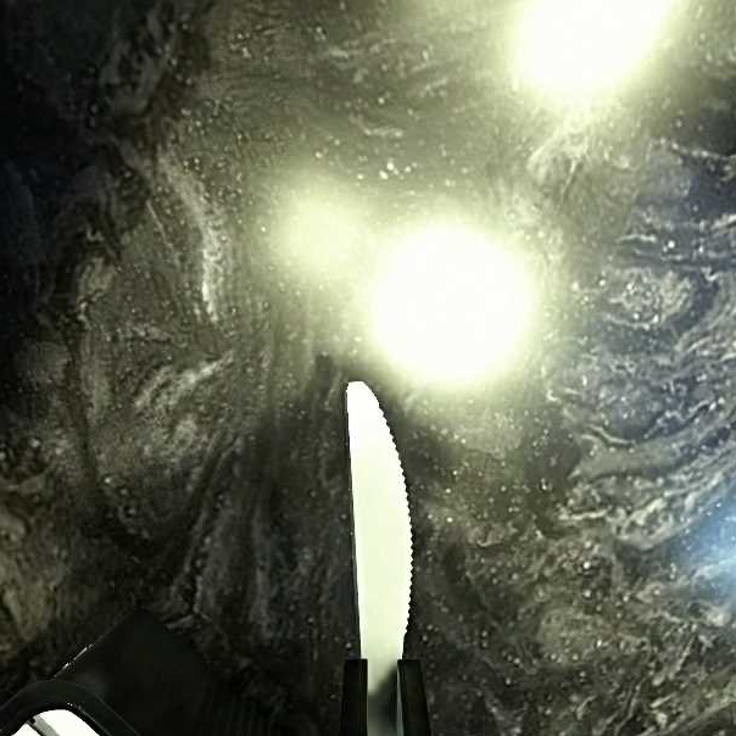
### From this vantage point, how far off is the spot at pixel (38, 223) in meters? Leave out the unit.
0.222

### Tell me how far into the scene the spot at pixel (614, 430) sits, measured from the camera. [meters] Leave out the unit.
0.233

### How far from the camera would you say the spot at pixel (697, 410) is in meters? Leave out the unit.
0.231

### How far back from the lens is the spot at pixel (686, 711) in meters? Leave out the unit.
0.250

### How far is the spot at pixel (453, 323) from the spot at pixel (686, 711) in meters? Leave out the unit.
0.221

